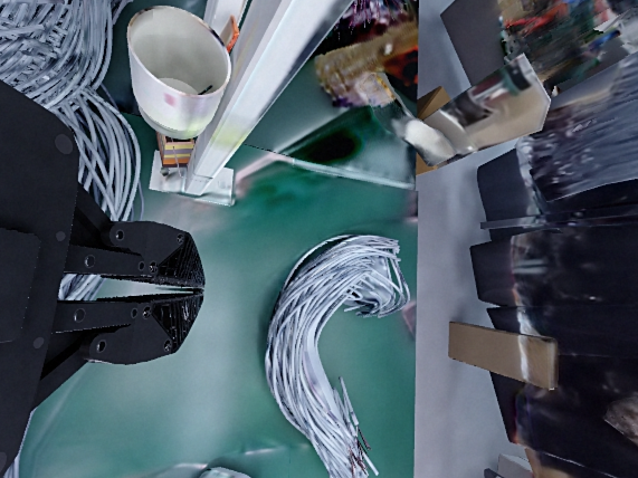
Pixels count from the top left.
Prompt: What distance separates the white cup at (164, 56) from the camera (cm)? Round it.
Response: 26 cm

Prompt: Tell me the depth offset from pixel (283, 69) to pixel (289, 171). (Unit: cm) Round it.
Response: 45 cm

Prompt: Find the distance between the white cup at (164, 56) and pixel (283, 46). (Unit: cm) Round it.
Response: 16 cm

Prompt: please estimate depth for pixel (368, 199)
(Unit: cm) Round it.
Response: 75 cm

